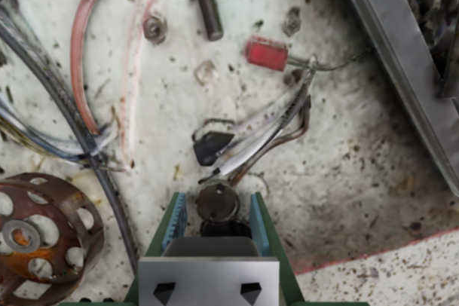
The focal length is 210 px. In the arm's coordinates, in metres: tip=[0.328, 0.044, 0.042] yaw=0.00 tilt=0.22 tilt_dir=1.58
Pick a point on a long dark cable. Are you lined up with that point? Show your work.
Long dark cable: at (81, 126)
Going straight down, the gripper lands at: (217, 204)
Gap right in the image ~ -0.091 m
Gap up in the image ~ 0.056 m
Image right, in the arm's axes = (cos(yaw), sin(yaw)) = (cos(0.00), sin(0.00)) = (1.000, 0.000)
Image up, in the arm's axes = (-sin(yaw), cos(yaw)) = (0.000, 1.000)
Move = gap right * image right + gap up * image up = -0.091 * (1.000, 0.000) + 0.056 * (0.000, 1.000) = (-0.091, 0.056) m
Goal = tip + move = (0.328, 0.044) + (-0.091, 0.056) = (0.237, 0.100) m
Distance to move = sqrt((-0.091)**2 + 0.056**2) = 0.107 m
Lined up (within 0.02 m)? 0.107 >= 0.02, so no
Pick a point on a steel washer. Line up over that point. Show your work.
Steel washer: at (23, 225)
Going straight down, the gripper lands at: (217, 204)
Gap right in the image ~ -0.151 m
Gap up in the image ~ -0.019 m
Image right, in the arm's axes = (cos(yaw), sin(yaw)) = (cos(0.00), sin(0.00)) = (1.000, 0.000)
Image up, in the arm's axes = (-sin(yaw), cos(yaw)) = (0.000, 1.000)
Move = gap right * image right + gap up * image up = -0.151 * (1.000, 0.000) + (-0.019) * (0.000, 1.000) = (-0.151, -0.019) m
Goal = tip + move = (0.328, 0.044) + (-0.151, -0.019) = (0.177, 0.025) m
Distance to move = sqrt((-0.151)**2 + (-0.019)**2) = 0.152 m
Lined up before moving (within 0.02 m)? 0.152 >= 0.02, so no
